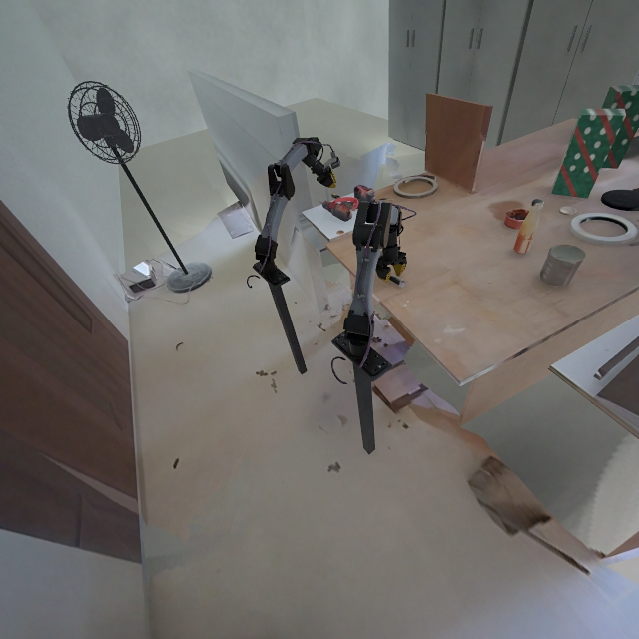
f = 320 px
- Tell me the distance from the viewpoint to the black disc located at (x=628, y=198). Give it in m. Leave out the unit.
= 1.38
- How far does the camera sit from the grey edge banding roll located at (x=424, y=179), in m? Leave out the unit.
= 1.80
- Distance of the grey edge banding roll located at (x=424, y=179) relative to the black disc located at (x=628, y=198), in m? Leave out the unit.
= 0.90
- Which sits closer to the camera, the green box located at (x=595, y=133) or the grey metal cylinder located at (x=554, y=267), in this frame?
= grey metal cylinder
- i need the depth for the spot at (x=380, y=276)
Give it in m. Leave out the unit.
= 1.21
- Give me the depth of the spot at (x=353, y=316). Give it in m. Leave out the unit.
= 0.94
